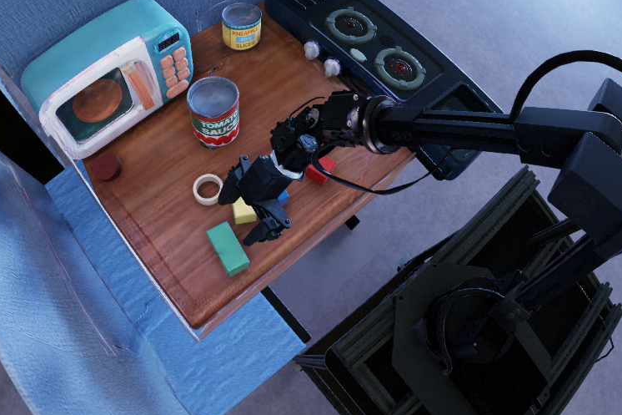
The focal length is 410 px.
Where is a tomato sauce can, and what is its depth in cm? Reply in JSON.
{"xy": [209, 109], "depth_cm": 51.1}
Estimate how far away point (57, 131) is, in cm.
45.8
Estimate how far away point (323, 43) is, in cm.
59.8
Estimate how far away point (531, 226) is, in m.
0.613
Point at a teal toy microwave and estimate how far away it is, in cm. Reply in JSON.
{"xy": [112, 63], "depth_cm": 43.7}
